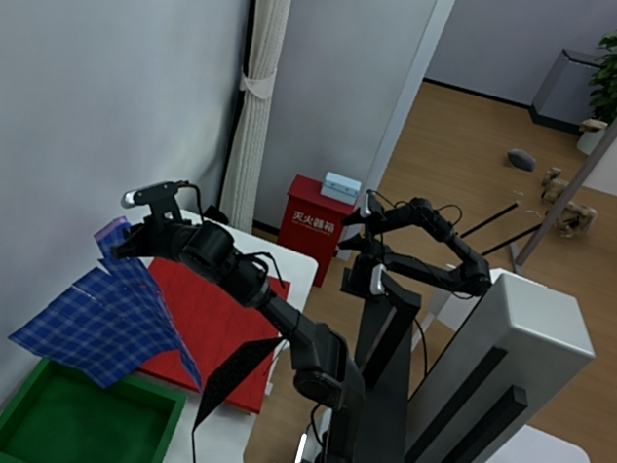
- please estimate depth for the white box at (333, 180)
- Roughly 2.32 m.
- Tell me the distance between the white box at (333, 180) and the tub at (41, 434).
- Roughly 1.67 m.
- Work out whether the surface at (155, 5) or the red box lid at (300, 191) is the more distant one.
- The red box lid at (300, 191).
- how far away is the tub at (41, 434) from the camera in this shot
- Roughly 1.02 m.
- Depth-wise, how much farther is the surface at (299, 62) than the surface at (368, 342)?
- Roughly 0.92 m.
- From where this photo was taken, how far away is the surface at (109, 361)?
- Roughly 1.06 m.
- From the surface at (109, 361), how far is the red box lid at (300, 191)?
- Roughly 1.47 m.
